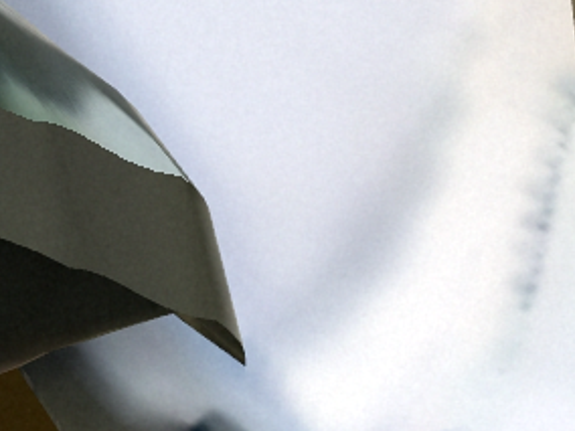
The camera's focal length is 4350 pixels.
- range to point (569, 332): 55.5 cm
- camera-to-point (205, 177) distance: 56.9 cm
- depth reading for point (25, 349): 54.1 cm
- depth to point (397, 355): 55.4 cm
